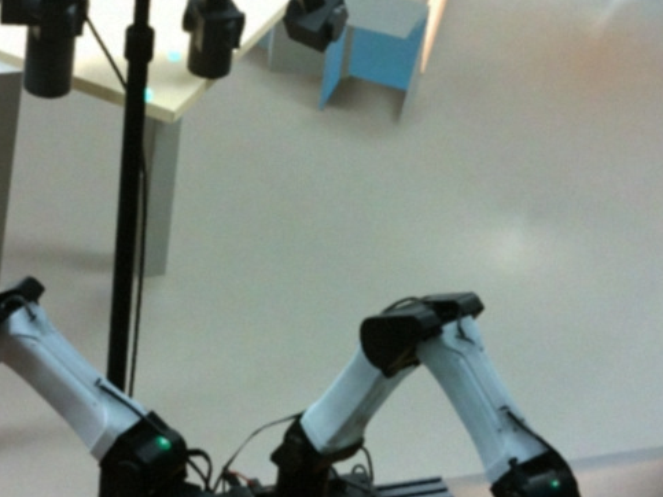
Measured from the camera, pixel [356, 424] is 417 centimetres away.
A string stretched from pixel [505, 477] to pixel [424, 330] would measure 18 centimetres.
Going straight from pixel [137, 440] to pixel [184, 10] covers 144 centimetres.
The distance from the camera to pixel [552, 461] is 394 centimetres.
